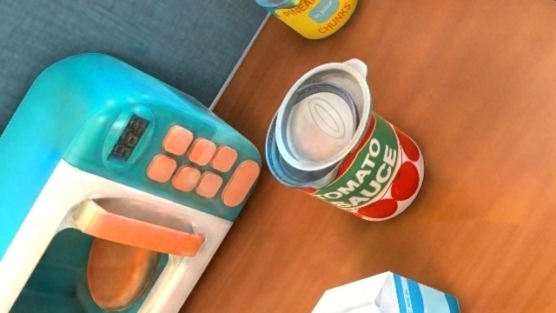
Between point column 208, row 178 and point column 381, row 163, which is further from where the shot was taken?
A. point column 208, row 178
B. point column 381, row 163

A

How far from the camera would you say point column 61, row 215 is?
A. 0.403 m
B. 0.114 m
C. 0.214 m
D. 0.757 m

A

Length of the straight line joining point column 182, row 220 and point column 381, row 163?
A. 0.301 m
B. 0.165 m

B

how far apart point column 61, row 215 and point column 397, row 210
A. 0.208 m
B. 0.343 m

A

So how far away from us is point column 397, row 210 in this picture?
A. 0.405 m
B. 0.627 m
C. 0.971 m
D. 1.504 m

A

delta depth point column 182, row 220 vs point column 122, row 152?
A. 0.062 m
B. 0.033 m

A

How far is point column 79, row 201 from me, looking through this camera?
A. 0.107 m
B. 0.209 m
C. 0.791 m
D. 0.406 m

D

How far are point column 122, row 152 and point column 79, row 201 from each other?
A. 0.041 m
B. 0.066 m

A

